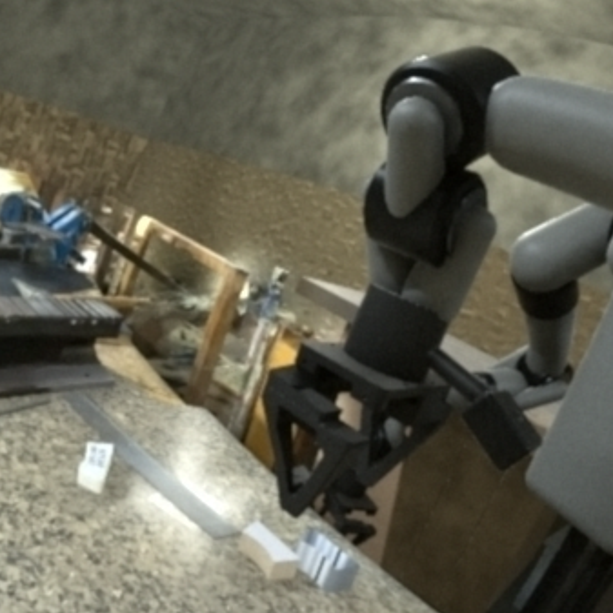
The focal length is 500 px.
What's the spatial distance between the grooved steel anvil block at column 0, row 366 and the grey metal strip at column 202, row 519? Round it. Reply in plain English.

The actual distance between the grooved steel anvil block at column 0, row 366 and the grey metal strip at column 202, row 519 is close to 0.27 m.

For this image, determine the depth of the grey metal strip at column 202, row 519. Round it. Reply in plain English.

From the lens, the grey metal strip at column 202, row 519 is about 0.36 m away.

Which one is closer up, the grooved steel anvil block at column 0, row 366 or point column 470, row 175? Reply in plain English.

Of point column 470, row 175 and the grooved steel anvil block at column 0, row 366, the one nearer the lens is point column 470, row 175.

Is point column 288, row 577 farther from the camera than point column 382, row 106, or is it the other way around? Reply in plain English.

Given point column 288, row 577 and point column 382, row 106, the farther one from the lens is point column 288, row 577.

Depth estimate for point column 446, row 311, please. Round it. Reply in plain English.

The distance from the camera to point column 446, row 311 is 0.28 m.

